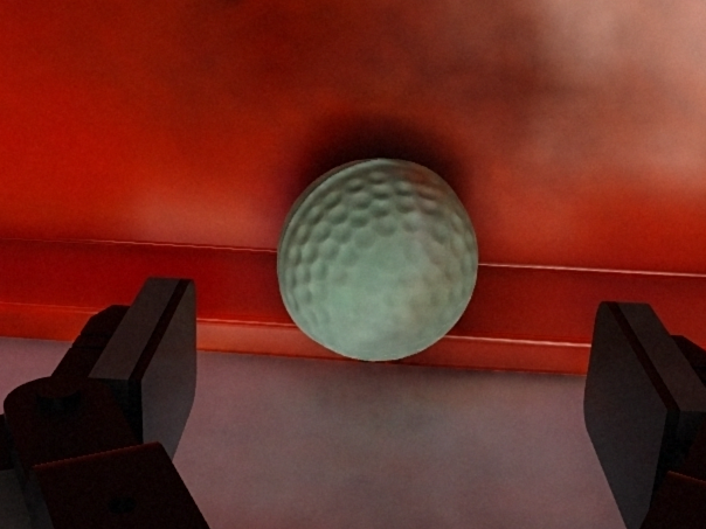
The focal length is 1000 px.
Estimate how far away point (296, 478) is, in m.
0.189
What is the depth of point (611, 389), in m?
0.145
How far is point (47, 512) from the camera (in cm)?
8.6
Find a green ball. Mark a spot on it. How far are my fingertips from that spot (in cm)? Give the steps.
Where the fingertips would meet: at (392, 347), depth ~ 15.8 cm
Green ball: at (381, 284), depth ~ 18.1 cm
Ahead = object depth - fingertip depth = 18.1 - 15.8 = 2.3 cm
Right of the fingertips ~ -0.1 cm
Down from the fingertips ~ -1.0 cm
Distance = sqrt(ahead**2 + right**2 + down**2) = sqrt(2.3**2 + (-0.1)**2 + (-1.0)**2) = 2.5 cm
